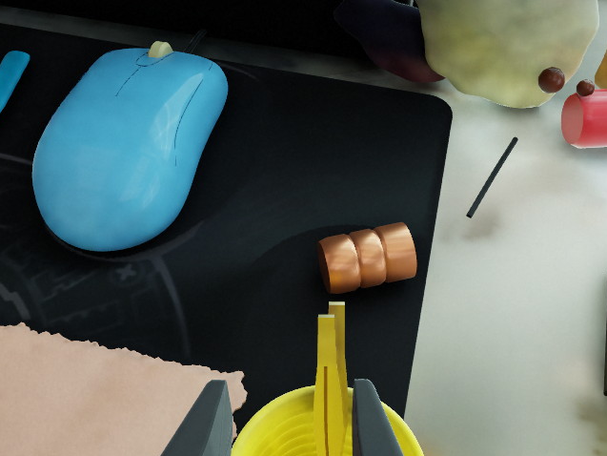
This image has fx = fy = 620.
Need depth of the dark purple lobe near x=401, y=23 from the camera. 28.1 centimeters
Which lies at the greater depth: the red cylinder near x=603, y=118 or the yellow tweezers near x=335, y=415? The red cylinder
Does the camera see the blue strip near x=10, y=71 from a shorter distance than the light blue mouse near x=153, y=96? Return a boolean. False
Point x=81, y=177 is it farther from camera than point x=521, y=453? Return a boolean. True
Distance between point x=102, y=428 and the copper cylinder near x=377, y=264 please 11.1 centimeters
